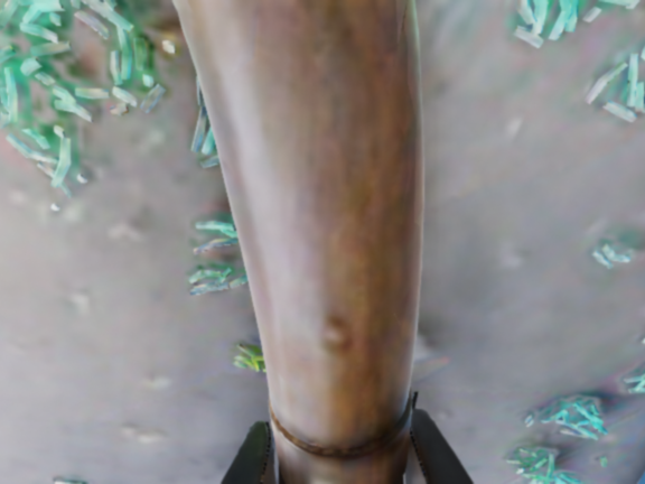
[request] For the spot at pixel column 272, row 476 and the spot at pixel column 435, row 53, whose distance to the camera is larger?
[reply] the spot at pixel column 272, row 476
[request] Work out how far the spot at pixel column 293, row 467 is from the camera's viewpoint.
[reply] 7.7 centimeters
[request] What depth would a depth sensor at the camera report for the spot at pixel column 289, row 468?
[reply] 7.9 centimeters
[request] Does the spot at pixel column 513, row 290 fall at a range of less than 5 centimeters from the camera? Return a boolean.
[reply] false
[request] Is the spot at pixel column 206, row 384 nearer the camera than the spot at pixel column 429, row 463, or is it the reverse?
[reply] the spot at pixel column 429, row 463
